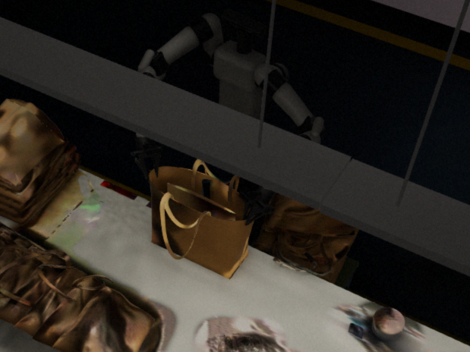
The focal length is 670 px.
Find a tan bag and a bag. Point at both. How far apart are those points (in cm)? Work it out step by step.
Tan bag: at (178, 221), depth ≈ 230.0 cm
Bag: at (107, 334), depth ≈ 217.6 cm
Offset in the image plane ≈ 43.4 cm
Depth offset = 230.0 − 217.6 = 12.4 cm
Distance = √(offset in the image plane² + depth offset²) = √(43.4² + 12.4²) = 45.1 cm
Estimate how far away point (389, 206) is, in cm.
142.0
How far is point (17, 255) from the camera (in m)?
2.314
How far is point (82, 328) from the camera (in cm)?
213.4
